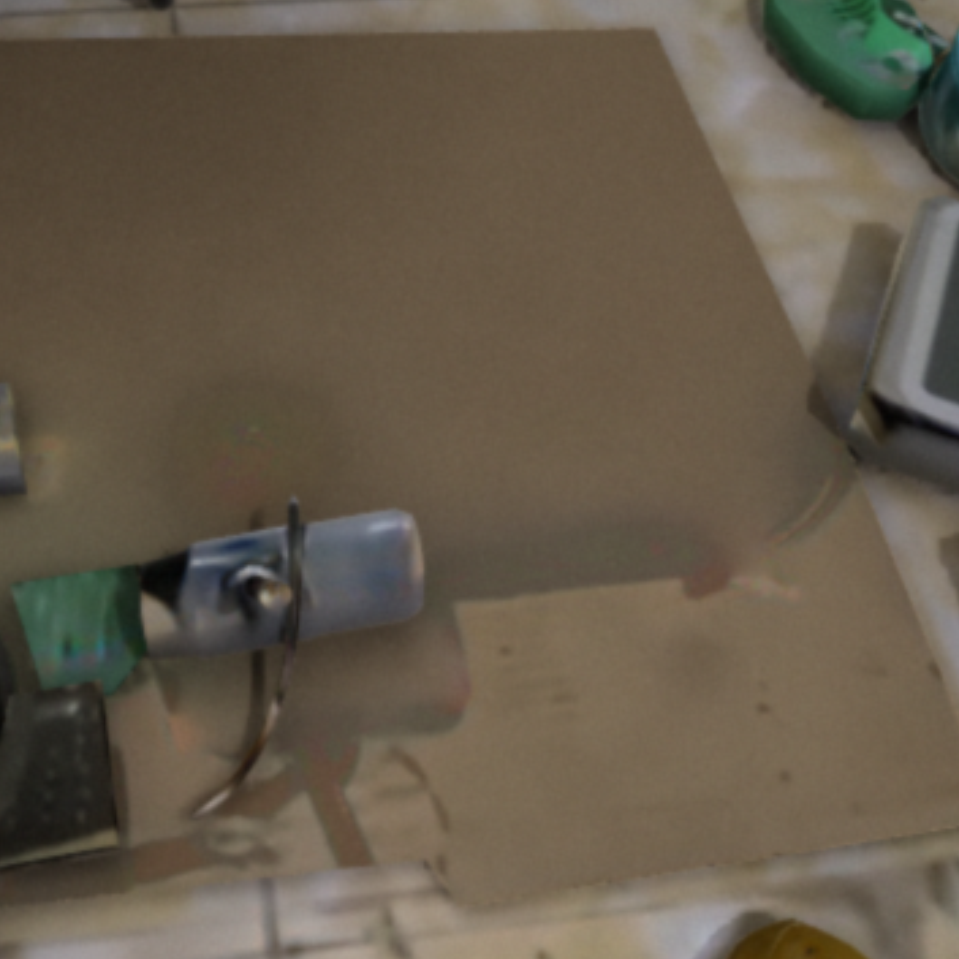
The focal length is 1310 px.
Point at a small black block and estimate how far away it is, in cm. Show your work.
Location: (63, 810)
Edges: (39, 690), (59, 863)
Size in pixels = √((59 − 39)² + (863 − 690)²) = 174 px
True size ≈ 6.4 cm
Distance = focal length × true size / size in pixels = 1310 × 6.4 / 174 = 48.2 cm
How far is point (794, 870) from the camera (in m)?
0.490
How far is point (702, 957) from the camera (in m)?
0.472
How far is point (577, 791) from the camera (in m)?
0.496
